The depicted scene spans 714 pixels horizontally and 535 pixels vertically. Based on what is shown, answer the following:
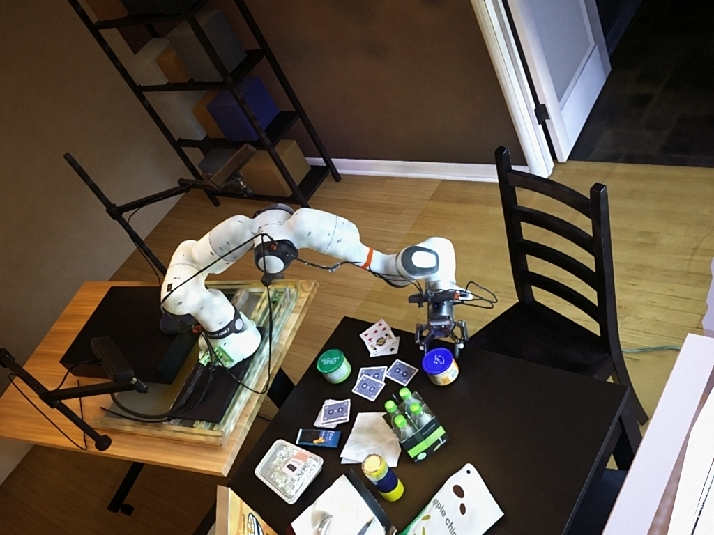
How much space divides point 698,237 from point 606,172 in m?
0.61

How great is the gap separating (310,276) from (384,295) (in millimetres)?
497

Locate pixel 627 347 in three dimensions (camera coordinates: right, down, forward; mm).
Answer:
(1012, 301, 2825)

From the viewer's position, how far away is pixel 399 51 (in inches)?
136.91

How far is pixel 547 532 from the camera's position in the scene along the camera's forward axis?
1695mm

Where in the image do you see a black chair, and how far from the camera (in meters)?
(583, 353), 2.340 meters

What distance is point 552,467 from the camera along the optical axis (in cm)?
179.9

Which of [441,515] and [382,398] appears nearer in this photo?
[441,515]

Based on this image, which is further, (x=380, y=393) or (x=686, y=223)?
(x=686, y=223)

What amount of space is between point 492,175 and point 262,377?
1.90 meters

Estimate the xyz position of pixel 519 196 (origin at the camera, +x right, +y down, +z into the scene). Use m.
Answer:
(0.787, -0.342, 3.649)

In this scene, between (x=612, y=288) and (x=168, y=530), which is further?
(x=168, y=530)

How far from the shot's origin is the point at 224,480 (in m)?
3.18

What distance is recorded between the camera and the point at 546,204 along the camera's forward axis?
3537mm

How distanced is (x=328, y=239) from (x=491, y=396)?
60.4cm

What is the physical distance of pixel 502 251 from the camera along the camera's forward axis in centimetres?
344.3

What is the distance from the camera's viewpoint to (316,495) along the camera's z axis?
6.639 feet

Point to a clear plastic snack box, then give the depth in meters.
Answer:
[297, 471], 2.011 meters

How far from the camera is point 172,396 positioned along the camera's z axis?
8.153ft
